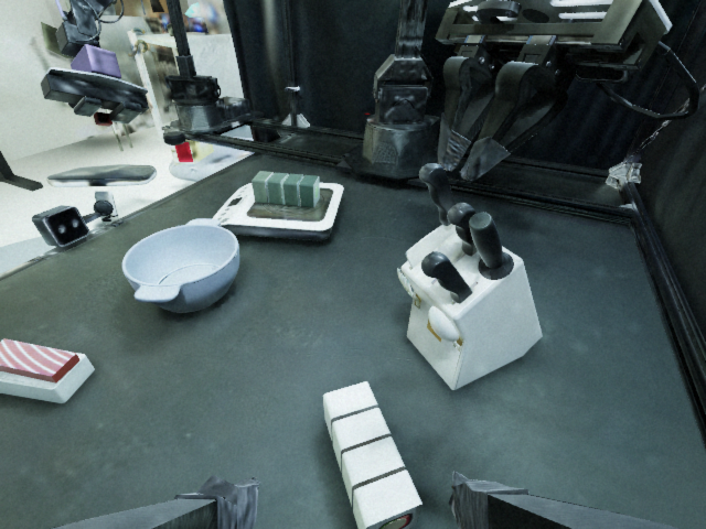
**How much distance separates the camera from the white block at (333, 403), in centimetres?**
The white block at (333, 403) sits about 26.7cm away.

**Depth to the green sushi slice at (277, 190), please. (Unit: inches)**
The camera is 20.3in from the green sushi slice at (277, 190).

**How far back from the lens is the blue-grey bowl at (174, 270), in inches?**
I'd say 17.4in.

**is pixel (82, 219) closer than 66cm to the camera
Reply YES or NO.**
YES

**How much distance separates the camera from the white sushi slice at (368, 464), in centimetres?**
I'd estimate 23.3cm.

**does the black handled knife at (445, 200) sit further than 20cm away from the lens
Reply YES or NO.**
YES

